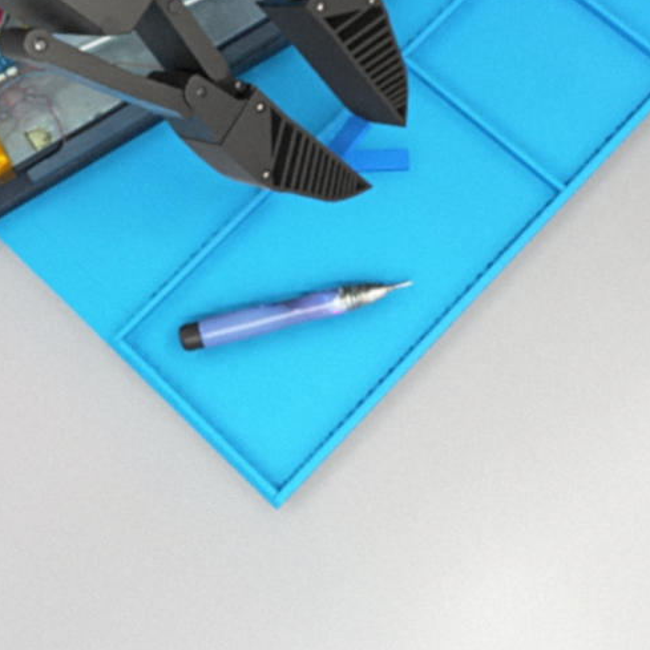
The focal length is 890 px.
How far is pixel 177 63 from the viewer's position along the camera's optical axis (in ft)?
0.895

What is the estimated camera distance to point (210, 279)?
14.54 inches

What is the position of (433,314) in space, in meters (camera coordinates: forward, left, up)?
(0.364, -0.044, 0.005)

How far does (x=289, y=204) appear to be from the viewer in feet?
1.234

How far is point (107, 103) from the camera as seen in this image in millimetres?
380

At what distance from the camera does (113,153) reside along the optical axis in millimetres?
383

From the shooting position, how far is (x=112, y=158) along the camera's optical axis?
0.382 m

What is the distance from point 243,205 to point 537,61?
0.142m

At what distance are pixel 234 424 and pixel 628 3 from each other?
25.1 centimetres

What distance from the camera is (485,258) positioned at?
369 mm

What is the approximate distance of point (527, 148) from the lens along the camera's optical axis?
37.9 cm

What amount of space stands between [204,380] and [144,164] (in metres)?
0.098

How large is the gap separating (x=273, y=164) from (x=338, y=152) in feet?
0.172

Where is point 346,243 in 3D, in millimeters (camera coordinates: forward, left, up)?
(372, -9, 34)

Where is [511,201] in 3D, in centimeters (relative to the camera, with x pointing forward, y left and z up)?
(37.4, -7.8, 5.2)

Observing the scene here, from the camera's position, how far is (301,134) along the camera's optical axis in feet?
0.959

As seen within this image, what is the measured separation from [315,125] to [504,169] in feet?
0.271
